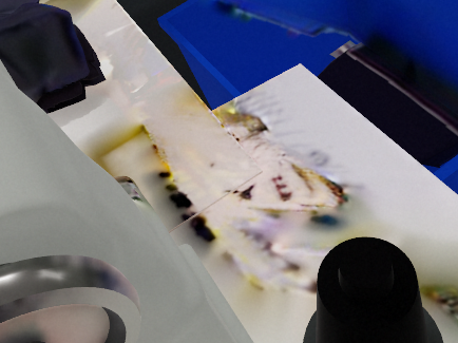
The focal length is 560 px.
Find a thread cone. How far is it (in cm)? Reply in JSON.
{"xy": [359, 307], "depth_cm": 26.1}
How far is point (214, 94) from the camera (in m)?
1.506
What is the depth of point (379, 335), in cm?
26.1
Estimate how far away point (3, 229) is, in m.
0.298
